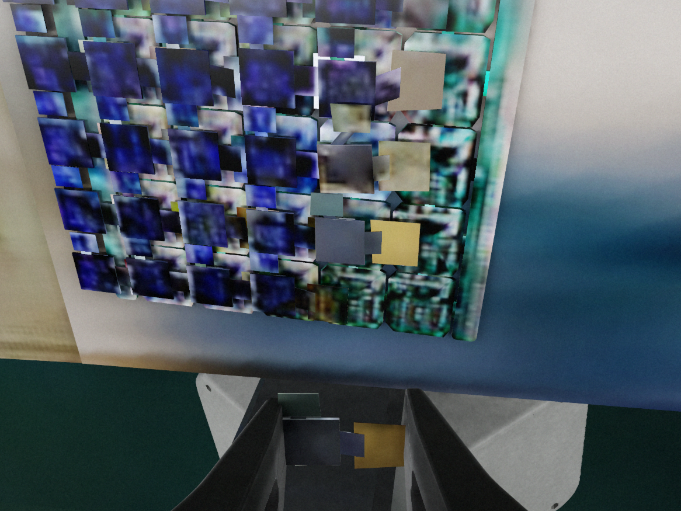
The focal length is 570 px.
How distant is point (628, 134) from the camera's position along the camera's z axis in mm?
119

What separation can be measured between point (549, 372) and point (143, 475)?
4.965 feet

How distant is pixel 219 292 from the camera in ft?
0.510

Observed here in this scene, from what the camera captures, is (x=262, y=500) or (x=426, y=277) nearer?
(x=262, y=500)

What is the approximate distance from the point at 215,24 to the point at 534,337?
10.7cm

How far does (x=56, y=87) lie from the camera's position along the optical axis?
134mm

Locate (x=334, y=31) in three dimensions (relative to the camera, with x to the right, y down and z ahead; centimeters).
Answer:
(-0.1, -4.5, 11.6)

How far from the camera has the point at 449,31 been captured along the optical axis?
0.375ft

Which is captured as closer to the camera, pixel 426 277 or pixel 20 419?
pixel 426 277

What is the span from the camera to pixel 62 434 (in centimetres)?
143.4

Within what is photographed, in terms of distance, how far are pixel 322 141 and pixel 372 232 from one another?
0.024 m

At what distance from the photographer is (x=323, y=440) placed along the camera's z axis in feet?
0.365

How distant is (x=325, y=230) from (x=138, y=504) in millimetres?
1632

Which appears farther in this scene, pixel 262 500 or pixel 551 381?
pixel 551 381

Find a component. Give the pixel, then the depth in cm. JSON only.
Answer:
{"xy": [308, 449], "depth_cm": 11.3}

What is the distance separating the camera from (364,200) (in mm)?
136

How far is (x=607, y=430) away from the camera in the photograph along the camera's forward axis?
3.657ft

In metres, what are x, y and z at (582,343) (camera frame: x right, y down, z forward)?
(0.062, 0.023, 0.147)
